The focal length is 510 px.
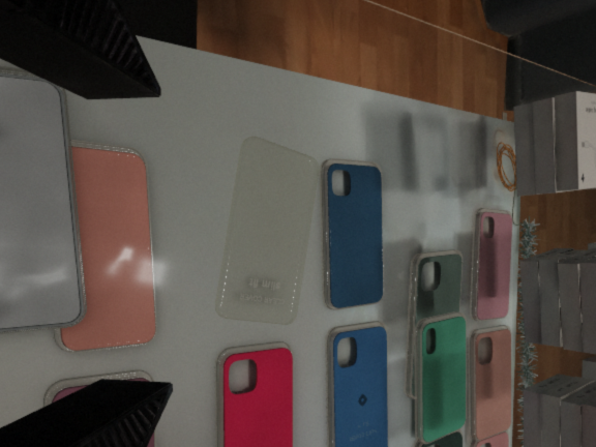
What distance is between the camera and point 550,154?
1.423 feet

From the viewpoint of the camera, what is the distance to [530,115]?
449 millimetres

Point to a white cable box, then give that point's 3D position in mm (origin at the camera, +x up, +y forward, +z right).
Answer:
[586,139], at (69, 425, 245)

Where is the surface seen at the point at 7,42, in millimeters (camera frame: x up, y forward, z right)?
(43, 138, -70)

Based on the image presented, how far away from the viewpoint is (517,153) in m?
0.46

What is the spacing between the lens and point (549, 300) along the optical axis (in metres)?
0.44

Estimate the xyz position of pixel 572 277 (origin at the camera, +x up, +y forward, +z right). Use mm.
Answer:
(-48, 422, 238)

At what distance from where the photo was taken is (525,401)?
463 mm

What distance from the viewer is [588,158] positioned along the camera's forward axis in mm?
427

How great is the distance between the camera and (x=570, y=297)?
42.5cm

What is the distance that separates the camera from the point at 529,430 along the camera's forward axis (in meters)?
0.46
